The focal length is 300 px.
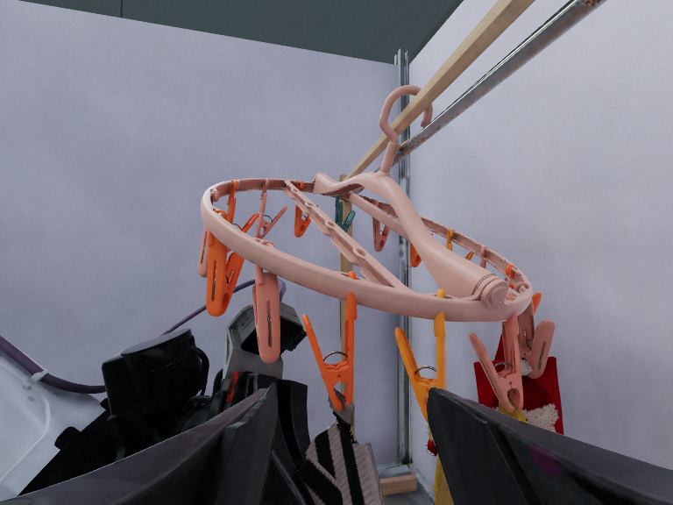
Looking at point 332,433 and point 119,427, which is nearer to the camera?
point 332,433

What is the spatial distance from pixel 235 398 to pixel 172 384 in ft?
0.252

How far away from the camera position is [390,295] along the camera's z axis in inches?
7.10

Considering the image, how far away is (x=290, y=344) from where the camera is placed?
275mm

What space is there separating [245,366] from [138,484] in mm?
220

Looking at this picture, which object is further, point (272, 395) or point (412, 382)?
point (412, 382)

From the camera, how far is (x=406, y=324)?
2.306 ft

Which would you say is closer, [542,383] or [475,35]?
[475,35]

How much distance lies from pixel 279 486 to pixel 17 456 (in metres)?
0.208

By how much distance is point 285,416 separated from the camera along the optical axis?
23.0 cm

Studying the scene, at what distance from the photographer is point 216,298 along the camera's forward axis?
23.3 centimetres

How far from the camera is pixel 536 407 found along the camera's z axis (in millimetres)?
259

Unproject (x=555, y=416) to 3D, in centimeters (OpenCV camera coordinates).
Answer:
(18.9, 14.1, 26.3)

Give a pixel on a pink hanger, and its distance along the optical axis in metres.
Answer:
(486, 302), 0.193 metres

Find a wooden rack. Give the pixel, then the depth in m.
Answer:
[567,12], 0.132 m

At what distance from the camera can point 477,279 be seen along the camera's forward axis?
0.198 metres

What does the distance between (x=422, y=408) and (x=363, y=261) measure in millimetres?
108

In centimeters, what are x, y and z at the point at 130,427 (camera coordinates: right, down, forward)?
(-17.6, 14.9, 25.9)

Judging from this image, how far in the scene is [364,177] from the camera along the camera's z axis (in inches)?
13.09
